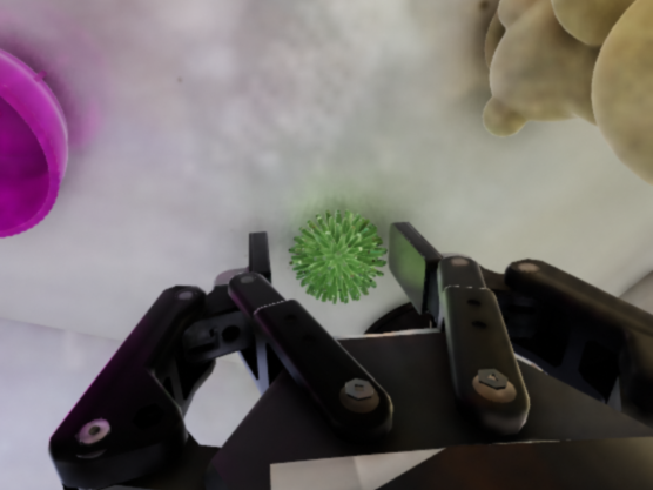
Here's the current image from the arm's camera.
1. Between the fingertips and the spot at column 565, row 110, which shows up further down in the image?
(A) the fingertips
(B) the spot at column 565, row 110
(A) the fingertips
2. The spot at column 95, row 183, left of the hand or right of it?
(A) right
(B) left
(B) left
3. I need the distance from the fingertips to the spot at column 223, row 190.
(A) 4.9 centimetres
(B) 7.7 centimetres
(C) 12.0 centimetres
(A) 4.9 centimetres
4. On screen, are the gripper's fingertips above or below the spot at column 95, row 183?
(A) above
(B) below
(B) below
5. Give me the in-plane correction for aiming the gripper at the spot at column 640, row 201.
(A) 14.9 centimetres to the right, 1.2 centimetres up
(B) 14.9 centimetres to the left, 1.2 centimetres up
(A) 14.9 centimetres to the right, 1.2 centimetres up
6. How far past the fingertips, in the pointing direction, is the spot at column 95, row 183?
0.6 centimetres.
